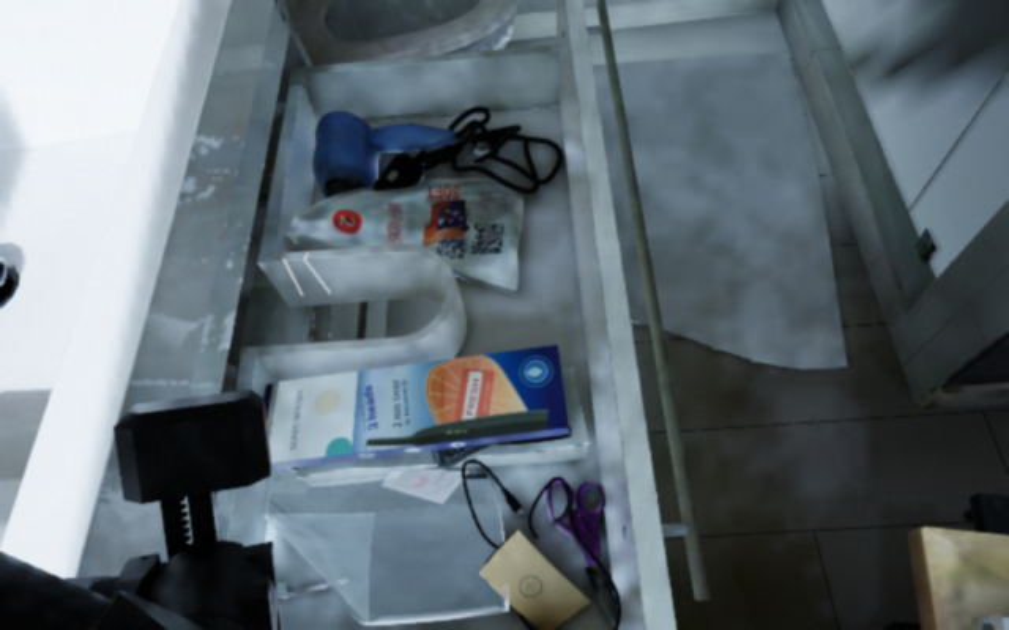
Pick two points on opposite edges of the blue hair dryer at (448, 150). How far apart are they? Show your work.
Real span: about 29.9 cm
Edges: (313, 154), (561, 148)
Span in the image = sqrt((561 - 313)^2 + (154 - 148)^2) = 248 px
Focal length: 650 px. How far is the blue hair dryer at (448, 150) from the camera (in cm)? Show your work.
Depth = focal length * real span / span in the image = 650 * 29.9 / 248 = 78.4 cm
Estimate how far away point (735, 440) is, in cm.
124.4
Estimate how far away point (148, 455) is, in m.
0.281
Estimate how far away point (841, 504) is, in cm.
116.8
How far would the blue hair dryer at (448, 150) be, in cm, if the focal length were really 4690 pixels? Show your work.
Depth = focal length * real span / span in the image = 4690 * 29.9 / 248 = 565.4 cm
